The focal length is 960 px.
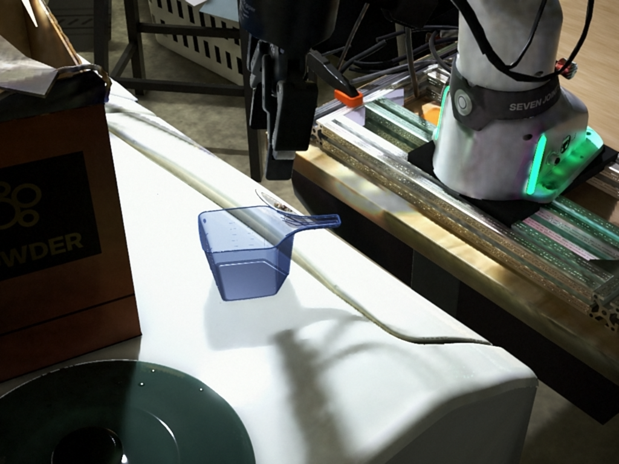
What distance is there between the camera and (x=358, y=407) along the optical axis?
2.597ft

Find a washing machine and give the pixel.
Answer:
(375, 294)

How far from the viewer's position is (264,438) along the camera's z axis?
0.766 meters

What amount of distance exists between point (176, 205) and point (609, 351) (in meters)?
0.478

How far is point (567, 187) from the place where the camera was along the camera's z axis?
1.161 meters

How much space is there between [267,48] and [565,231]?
1.670 feet

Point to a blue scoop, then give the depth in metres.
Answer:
(249, 243), 0.916 metres

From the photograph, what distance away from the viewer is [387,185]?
4.026ft

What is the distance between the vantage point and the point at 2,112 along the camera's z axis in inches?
26.31

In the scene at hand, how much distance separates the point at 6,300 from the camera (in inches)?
30.04

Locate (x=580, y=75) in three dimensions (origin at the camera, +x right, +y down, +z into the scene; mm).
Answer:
(408, -237, 1447)

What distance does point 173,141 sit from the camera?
3.837 ft

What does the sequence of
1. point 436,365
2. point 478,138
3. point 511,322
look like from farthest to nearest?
point 511,322 > point 478,138 > point 436,365

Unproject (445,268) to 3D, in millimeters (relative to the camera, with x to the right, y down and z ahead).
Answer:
(163, 44, 1155)

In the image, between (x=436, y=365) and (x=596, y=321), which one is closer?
(x=436, y=365)

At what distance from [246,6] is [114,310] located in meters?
0.283

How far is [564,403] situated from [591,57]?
821mm

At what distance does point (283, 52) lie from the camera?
726mm

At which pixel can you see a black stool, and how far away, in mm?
[100,53], 2454 mm

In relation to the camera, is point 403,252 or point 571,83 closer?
point 403,252
